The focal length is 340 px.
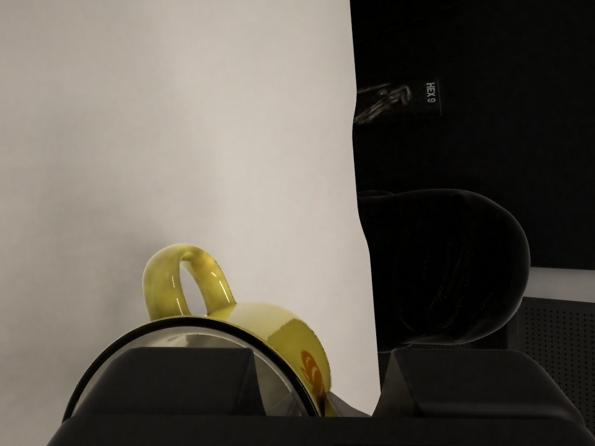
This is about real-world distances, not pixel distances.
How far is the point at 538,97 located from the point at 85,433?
2.720 feet

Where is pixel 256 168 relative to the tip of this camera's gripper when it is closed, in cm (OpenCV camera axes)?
(-4.8, -13.2, 19.6)

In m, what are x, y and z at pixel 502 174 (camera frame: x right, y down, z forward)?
(0.422, -0.099, 0.691)

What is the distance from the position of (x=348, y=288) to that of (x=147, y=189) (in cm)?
32.9

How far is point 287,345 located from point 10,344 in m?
0.16

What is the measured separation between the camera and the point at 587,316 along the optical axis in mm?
623

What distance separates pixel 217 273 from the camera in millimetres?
179

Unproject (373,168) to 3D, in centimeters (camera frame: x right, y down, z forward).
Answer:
(19.4, -13.8, 85.9)

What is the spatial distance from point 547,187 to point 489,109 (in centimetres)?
19.3

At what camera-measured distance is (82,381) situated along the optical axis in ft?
0.39

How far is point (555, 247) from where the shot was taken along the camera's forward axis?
644mm

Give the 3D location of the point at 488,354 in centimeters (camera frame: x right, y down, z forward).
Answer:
(2.6, 1.8, 4.6)

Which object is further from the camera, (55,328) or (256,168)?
(256,168)

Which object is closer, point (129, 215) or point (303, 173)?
point (129, 215)

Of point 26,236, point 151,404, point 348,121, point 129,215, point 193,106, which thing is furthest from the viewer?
point 348,121

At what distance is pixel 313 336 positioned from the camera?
17.9 cm

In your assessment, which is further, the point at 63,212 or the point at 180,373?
the point at 63,212

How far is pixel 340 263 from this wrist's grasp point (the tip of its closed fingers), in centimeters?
33.4

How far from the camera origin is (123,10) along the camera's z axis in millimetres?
239

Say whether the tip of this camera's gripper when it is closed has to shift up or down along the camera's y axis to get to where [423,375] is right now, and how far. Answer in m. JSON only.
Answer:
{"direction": "up", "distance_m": 0.058}

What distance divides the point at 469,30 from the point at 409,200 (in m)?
0.41

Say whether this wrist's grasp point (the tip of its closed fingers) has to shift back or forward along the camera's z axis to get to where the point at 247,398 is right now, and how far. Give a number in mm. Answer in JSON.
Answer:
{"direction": "back", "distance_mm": 101}

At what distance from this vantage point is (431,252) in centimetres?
55.2

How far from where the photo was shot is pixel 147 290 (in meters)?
0.13

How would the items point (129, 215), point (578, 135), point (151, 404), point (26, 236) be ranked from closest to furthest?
point (151, 404) < point (26, 236) < point (129, 215) < point (578, 135)

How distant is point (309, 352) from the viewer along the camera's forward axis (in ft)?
0.51

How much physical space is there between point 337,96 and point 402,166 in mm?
391
